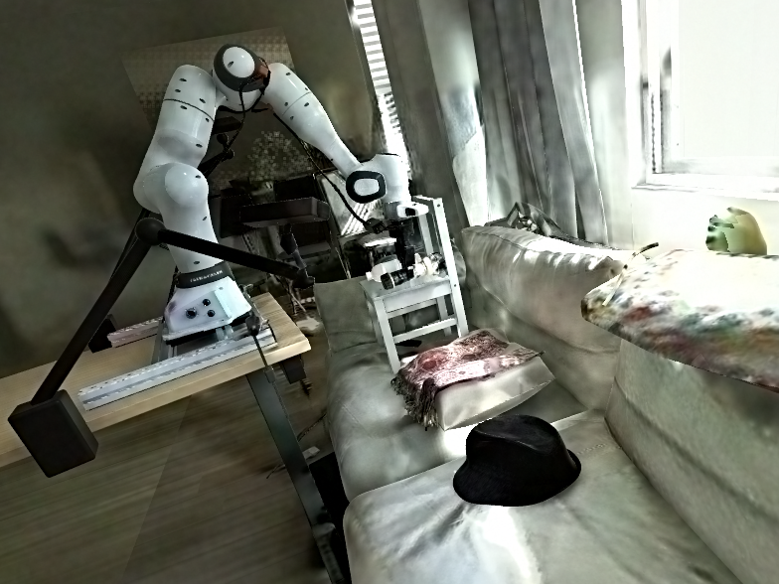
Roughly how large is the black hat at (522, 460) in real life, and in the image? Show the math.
Physical span ~ 24.6 cm
Opposite edges: (466, 460), (579, 460)
Apparent span = 579 - 466 = 113 px
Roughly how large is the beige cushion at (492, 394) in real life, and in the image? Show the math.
Physical span ~ 32.0 cm
Opposite edges: (437, 413), (552, 374)
Apparent span = sqrt((552 - 437)**2 + (413 - 374)**2) = 121 px
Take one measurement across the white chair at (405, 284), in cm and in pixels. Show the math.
Physical span ~ 31.4 cm
Opposite edges: (363, 293), (456, 274)
Apparent span = sqrt((456 - 363)**2 + (293 - 274)**2) = 95 px
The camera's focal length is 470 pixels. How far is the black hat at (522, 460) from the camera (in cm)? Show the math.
Distance from the camera = focal length * physical span / apparent span = 470 * 24.6 / 113 = 102.3 cm
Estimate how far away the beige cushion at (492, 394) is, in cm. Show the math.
Distance from the camera = focal length * physical span / apparent span = 470 * 32.0 / 121 = 124.3 cm
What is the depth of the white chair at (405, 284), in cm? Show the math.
Distance from the camera = focal length * physical span / apparent span = 470 * 31.4 / 95 = 155.3 cm
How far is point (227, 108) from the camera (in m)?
1.25
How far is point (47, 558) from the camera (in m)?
1.85
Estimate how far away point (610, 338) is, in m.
1.12
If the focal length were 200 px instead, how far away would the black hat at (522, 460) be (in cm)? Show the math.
Distance from the camera = focal length * physical span / apparent span = 200 * 24.6 / 113 = 43.5 cm
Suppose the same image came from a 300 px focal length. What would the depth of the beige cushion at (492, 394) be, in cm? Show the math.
Distance from the camera = focal length * physical span / apparent span = 300 * 32.0 / 121 = 79.3 cm
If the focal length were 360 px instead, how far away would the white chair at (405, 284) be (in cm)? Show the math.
Distance from the camera = focal length * physical span / apparent span = 360 * 31.4 / 95 = 119.0 cm
